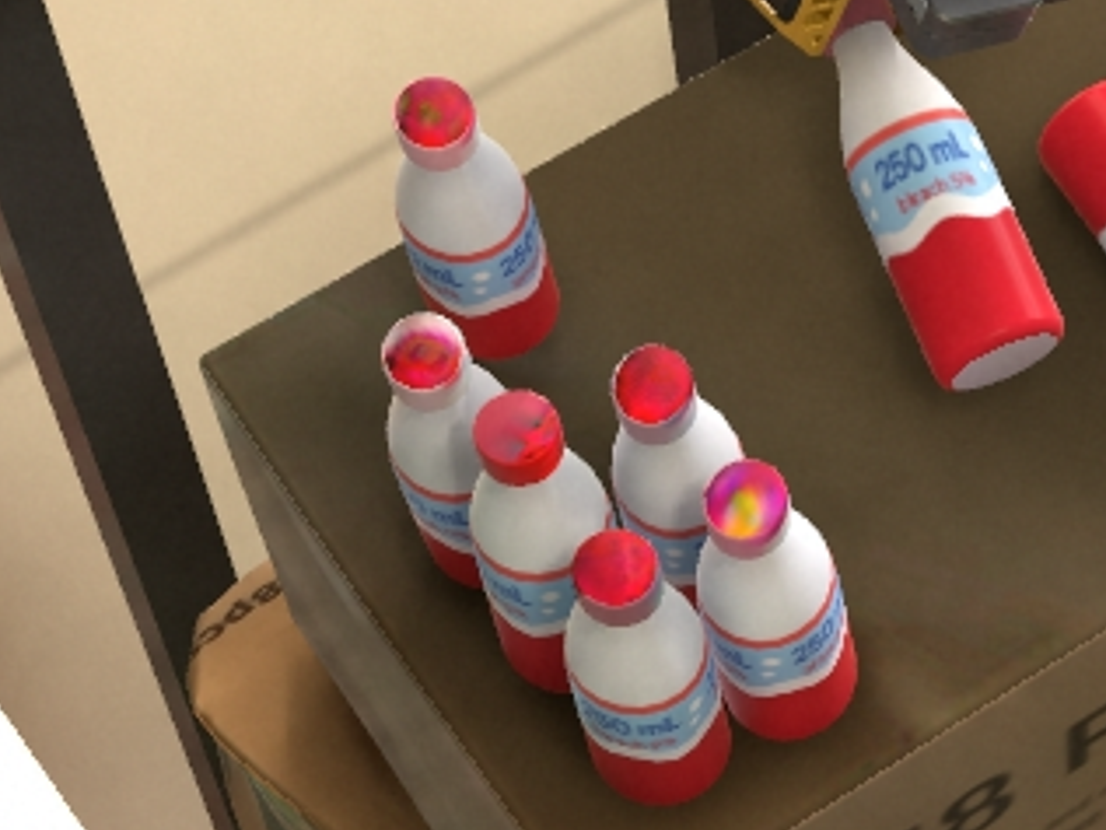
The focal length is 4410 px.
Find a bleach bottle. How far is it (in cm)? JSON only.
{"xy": [964, 309], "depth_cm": 144.9}
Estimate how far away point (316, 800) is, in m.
1.649
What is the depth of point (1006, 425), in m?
1.500
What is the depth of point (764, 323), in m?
1.520
